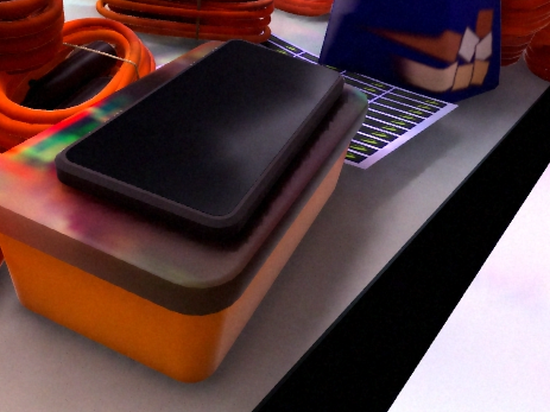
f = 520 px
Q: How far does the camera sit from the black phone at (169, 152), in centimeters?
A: About 20.2 centimeters
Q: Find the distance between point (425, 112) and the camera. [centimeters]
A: About 38.1 centimeters
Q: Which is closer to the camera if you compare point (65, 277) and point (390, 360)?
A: Point (65, 277)
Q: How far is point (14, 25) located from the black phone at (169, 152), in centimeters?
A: About 13.2 centimeters
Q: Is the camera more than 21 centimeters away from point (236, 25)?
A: Yes
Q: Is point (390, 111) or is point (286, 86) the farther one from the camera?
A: Point (390, 111)
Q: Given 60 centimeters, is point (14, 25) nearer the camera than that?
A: Yes
